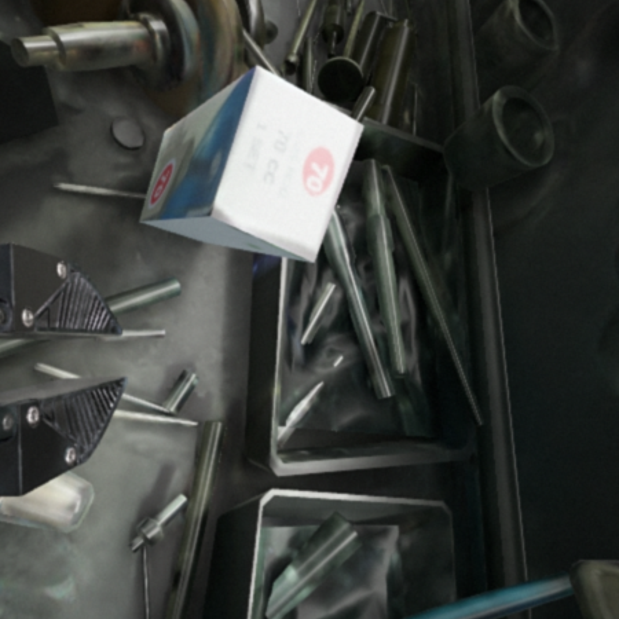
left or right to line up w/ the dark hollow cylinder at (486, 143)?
right
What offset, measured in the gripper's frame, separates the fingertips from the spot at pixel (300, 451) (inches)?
right: 3.4 inches, down: 2.3 inches and forward: 3.4 inches
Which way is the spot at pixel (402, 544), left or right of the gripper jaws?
right
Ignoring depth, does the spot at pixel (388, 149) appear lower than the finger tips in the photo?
no
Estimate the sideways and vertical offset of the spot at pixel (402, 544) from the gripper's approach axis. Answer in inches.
right: 5.7 inches and down: 4.3 inches
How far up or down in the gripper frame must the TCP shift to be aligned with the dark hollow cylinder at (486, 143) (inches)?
up: 5.2 inches
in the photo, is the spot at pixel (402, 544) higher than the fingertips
no
